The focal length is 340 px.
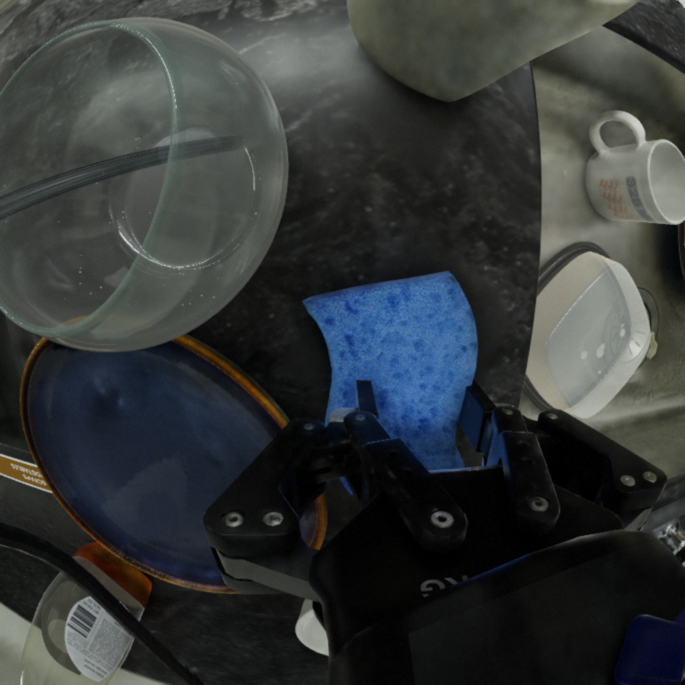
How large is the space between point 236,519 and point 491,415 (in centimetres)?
10.3

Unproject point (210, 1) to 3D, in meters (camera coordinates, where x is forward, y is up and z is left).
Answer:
(0.114, 0.192, 0.074)

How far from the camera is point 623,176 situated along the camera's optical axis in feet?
0.705

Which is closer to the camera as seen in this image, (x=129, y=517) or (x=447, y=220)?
(x=447, y=220)

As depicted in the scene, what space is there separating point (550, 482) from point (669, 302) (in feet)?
1.543

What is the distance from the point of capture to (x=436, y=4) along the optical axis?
0.056 m

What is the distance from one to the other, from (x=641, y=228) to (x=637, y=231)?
0.010 meters

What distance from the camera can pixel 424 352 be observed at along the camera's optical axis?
0.150 m

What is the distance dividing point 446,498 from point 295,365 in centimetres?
12.0

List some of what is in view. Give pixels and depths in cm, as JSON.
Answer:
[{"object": "clear straw", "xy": [101, 170], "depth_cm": 8.8}, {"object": "white mug", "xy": [647, 173], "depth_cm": 18.3}]

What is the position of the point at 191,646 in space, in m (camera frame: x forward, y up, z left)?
(0.212, -0.289, 0.144)

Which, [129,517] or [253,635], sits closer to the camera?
[129,517]

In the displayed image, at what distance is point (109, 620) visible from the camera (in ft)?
0.580

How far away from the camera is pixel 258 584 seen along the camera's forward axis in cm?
7.3

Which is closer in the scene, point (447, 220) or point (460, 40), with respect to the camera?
point (460, 40)

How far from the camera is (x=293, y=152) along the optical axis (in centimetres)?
14.6

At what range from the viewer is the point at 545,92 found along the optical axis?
0.781ft

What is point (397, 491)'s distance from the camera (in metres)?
0.076
